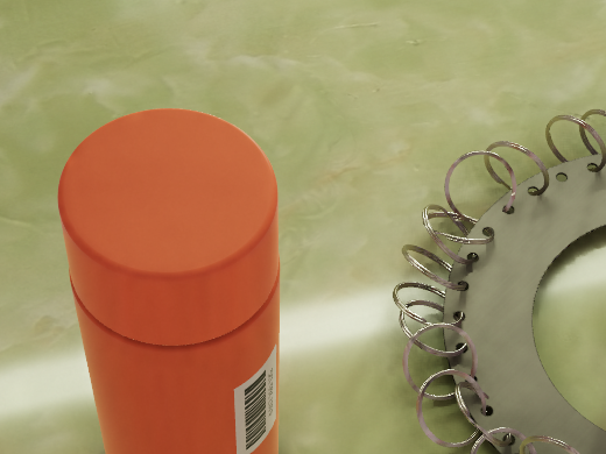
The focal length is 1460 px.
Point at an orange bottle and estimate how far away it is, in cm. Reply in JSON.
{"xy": [213, 424], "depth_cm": 35.9}
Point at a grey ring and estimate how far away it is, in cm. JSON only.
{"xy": [538, 403], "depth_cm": 43.2}
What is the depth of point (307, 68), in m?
0.50
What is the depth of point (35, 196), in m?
0.46
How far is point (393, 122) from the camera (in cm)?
48.7
